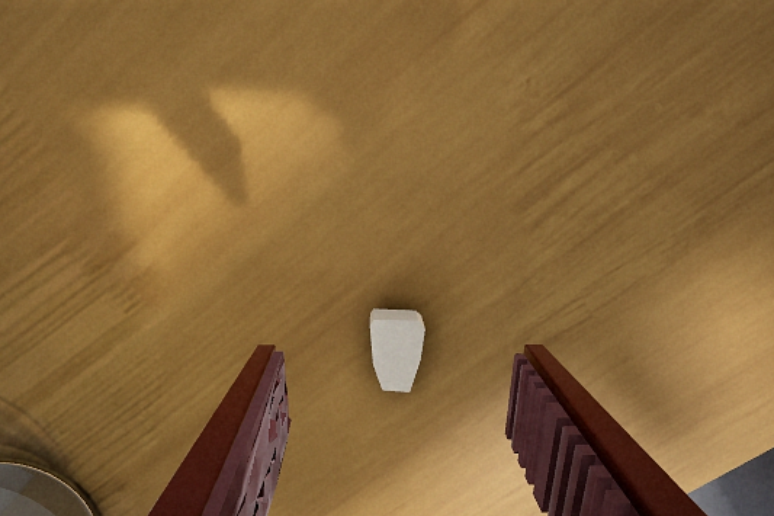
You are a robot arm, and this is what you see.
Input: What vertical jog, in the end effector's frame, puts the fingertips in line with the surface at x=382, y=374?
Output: Down 1.4 in.
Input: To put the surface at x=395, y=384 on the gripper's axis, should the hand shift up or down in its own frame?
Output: Down.
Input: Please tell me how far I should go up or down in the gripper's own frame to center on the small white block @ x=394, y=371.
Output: Down 1.4 in.
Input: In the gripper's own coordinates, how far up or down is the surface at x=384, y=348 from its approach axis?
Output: Down 1.0 in.
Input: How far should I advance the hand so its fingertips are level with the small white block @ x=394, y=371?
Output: 2.5 in.
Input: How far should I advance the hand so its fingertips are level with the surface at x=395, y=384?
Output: 2.5 in.
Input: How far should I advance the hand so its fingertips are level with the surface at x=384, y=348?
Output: 2.5 in.
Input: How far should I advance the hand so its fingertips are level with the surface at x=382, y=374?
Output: 2.5 in.
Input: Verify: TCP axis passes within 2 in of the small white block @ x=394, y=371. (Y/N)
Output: Y.
